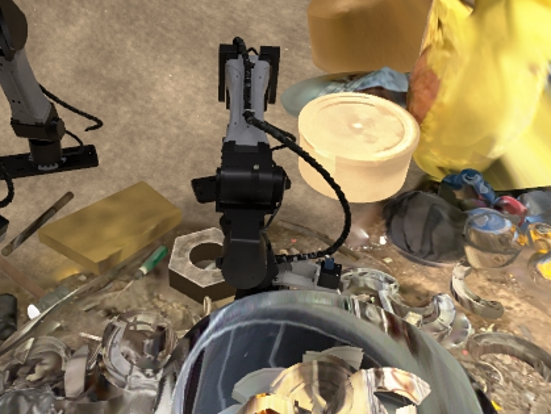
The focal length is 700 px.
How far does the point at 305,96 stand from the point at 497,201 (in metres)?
0.52

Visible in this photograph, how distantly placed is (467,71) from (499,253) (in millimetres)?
388

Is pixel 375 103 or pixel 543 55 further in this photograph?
pixel 375 103

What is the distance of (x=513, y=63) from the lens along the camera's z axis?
1364 millimetres

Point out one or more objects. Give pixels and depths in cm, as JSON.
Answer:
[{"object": "yellow sack", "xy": [488, 17], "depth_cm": 134.2}, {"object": "yellow rectangular block", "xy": [124, 226], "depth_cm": 129.6}, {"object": "curved half ring", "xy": [456, 288], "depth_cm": 123.8}]

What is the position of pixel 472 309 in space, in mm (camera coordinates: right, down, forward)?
(342, 178, 1221)

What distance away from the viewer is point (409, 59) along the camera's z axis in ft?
5.75

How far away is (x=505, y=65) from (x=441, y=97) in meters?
0.16

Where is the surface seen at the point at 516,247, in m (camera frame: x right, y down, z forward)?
(0.452, 0.076, 1.320)

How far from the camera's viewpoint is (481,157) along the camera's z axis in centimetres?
145.8

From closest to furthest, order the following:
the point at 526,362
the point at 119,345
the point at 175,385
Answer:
the point at 175,385
the point at 119,345
the point at 526,362

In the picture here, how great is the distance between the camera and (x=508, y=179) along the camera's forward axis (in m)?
1.49

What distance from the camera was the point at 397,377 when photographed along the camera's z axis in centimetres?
83.2

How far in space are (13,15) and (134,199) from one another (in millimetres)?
404

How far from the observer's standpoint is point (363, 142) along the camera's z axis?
141.9cm

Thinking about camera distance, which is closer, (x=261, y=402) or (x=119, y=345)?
(x=261, y=402)

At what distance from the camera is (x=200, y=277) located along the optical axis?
1189 mm

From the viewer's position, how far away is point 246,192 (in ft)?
2.95
